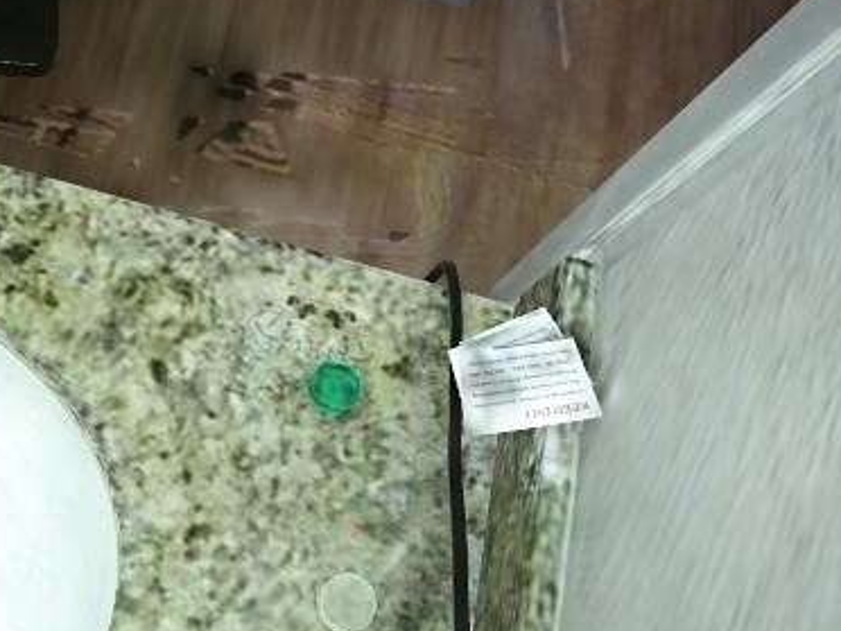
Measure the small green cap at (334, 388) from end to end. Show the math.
True size ≈ 3.4 cm
Opposite edges: (322, 364), (345, 410)
Apparent size = √((345 - 322)² + (410 - 364)²) = 51 px
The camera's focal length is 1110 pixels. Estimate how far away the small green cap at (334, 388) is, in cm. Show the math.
Depth = focal length · true size / apparent size = 1110 · 3.4 / 51 = 74.0 cm
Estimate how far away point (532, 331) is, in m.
0.664
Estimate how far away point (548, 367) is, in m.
0.651
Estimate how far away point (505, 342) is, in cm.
65.7
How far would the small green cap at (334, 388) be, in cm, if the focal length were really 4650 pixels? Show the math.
Depth = focal length · true size / apparent size = 4650 · 3.4 / 51 = 310.0 cm
